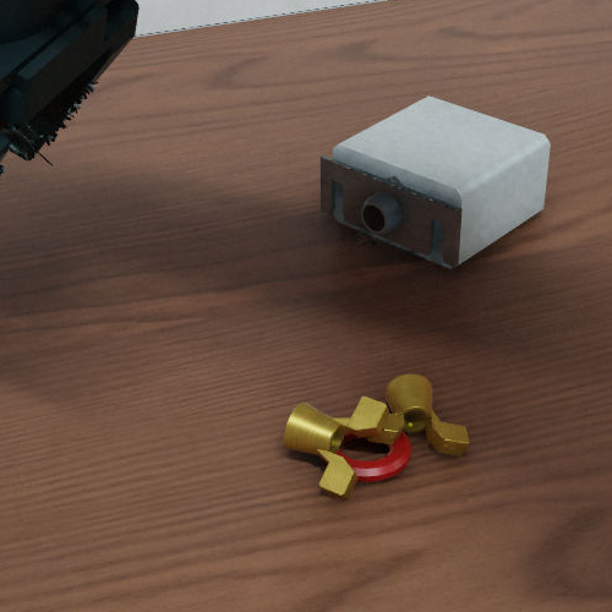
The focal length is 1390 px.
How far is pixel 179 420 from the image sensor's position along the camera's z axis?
0.597 metres

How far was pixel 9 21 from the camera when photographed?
421 mm

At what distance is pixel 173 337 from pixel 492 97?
317 millimetres

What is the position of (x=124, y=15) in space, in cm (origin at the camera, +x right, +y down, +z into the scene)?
(-6.2, -9.9, 47.2)

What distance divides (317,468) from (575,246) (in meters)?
0.221

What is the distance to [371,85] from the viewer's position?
2.912ft

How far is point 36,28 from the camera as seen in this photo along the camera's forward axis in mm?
432

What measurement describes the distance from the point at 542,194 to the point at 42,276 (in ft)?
0.866

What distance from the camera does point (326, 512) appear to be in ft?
1.795

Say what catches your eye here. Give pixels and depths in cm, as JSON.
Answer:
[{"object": "nut", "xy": [318, 425], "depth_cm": 55.6}, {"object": "cistern", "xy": [441, 206], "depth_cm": 67.6}]

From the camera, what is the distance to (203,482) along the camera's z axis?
0.562 metres

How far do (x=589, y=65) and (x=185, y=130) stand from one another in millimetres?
270

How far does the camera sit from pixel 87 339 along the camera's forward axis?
64.9cm

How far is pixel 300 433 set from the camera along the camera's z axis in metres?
0.557

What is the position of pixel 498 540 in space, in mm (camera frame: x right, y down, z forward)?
(74, 90, 533)
